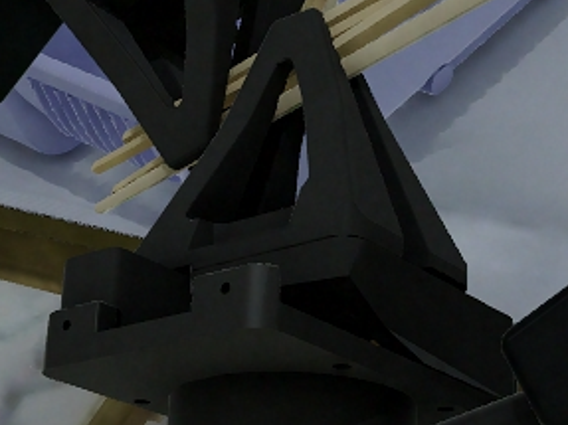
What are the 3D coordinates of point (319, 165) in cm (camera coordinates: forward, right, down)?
(31.2, 0.8, -1.1)

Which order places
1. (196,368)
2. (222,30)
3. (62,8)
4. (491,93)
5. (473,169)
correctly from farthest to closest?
(491,93) > (473,169) > (62,8) > (222,30) > (196,368)

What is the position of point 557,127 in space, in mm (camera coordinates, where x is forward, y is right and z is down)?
(730, 142, -44)

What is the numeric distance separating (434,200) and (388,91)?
64 mm

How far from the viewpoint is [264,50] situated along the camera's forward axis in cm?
35.4

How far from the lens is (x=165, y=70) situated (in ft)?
1.302

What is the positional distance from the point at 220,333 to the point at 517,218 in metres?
0.428

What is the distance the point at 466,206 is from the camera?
69.1 cm

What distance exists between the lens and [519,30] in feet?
2.628

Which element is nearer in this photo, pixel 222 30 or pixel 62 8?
pixel 222 30

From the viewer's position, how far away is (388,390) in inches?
11.87

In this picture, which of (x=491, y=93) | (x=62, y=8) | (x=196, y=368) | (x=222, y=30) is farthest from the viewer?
(x=491, y=93)

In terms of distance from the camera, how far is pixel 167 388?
31.0cm

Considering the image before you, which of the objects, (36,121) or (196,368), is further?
(36,121)

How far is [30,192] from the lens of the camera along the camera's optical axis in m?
0.744

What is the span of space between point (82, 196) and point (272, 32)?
0.396m

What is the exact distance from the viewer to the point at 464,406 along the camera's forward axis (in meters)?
0.317

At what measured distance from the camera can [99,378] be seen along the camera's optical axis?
12.00 inches

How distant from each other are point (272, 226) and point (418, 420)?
5.7cm

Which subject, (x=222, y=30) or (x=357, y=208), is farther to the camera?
(x=222, y=30)

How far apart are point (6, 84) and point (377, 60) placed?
0.171 metres

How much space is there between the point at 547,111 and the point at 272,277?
0.495 metres

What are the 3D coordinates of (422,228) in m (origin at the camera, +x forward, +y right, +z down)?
(0.321, 0.032, 0.004)
